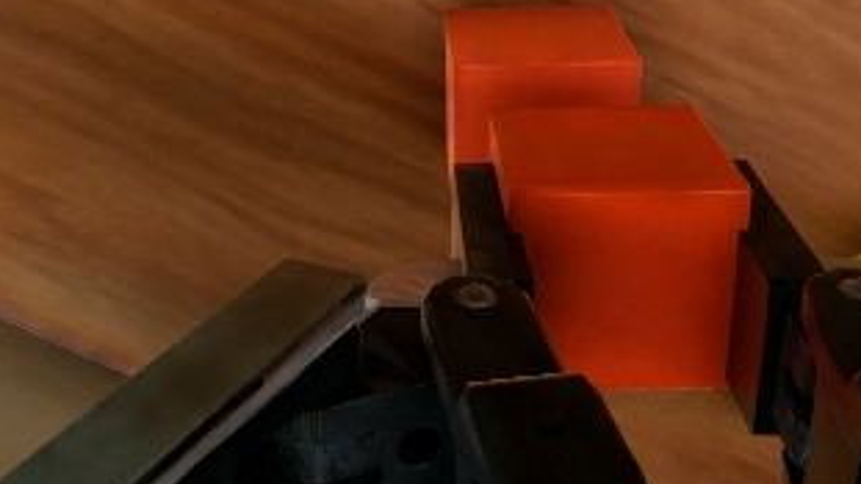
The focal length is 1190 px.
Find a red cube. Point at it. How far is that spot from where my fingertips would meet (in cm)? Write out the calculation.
Where the fingertips would meet: pixel (593, 222), depth ≈ 17.2 cm
Red cube: pixel (640, 316), depth ≈ 15.0 cm
Forward = object depth − fingertip depth = 15.0 − 17.2 = -2.2 cm
Right of the fingertips ≈ 0.1 cm
Down from the fingertips ≈ 1.1 cm
Total distance = √(forward² + right² + down²) = √((-2.2)² + 0.1² + 1.1²) = 2.5 cm
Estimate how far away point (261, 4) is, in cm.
21.0
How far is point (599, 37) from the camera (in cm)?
19.2
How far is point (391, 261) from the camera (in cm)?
23.0
